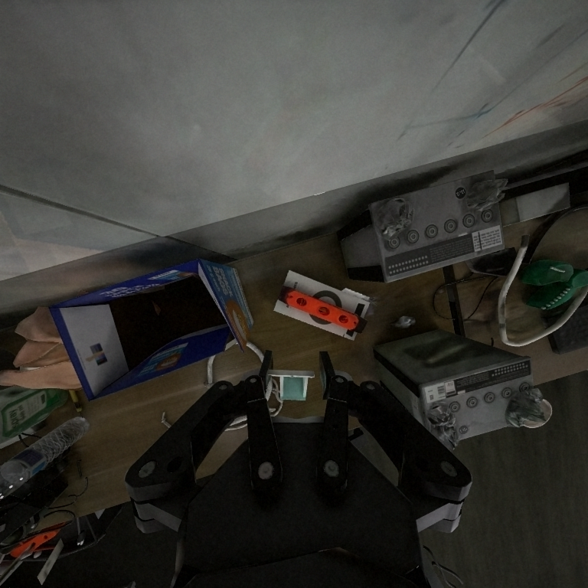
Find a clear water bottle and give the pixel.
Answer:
(27, 468)

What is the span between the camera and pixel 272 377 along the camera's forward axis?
0.545 meters

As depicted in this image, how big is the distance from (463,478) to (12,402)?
804 mm

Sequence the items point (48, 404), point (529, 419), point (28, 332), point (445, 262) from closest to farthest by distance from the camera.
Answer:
point (445, 262) → point (529, 419) → point (28, 332) → point (48, 404)

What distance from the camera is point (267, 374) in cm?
13.9

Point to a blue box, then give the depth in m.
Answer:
(94, 328), 0.311 m

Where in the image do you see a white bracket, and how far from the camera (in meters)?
[292, 389], 0.283 meters

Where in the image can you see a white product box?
(321,293)

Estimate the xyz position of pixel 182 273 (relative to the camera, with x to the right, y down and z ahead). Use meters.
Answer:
(-0.197, -0.036, 0.319)

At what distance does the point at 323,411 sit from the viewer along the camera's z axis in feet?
1.859

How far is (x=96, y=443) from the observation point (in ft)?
1.761

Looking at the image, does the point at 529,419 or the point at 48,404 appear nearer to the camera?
the point at 529,419

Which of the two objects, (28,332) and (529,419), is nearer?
(529,419)

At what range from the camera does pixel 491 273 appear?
0.522 metres

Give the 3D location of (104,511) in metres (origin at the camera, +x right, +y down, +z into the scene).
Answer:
(-0.840, 0.962, 0.801)

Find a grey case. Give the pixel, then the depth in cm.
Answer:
(425, 241), 31.8 cm

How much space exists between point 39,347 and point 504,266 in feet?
3.858

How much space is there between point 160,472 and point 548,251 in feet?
3.177

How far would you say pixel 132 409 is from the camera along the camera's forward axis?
1.743 ft

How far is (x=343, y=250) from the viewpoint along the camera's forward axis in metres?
0.503

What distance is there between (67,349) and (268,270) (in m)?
0.391

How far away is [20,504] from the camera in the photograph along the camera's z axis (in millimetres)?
443
